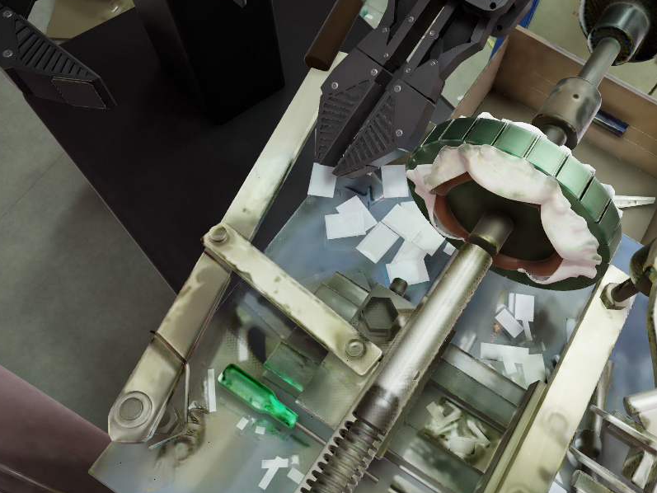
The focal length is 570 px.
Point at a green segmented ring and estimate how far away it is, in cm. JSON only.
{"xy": [506, 154], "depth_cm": 21.1}
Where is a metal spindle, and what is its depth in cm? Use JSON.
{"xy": [470, 261], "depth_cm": 23.2}
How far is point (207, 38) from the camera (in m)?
0.796
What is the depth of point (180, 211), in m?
0.901
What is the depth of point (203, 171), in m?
0.932
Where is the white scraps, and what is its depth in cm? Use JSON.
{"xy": [530, 363], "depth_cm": 37.6}
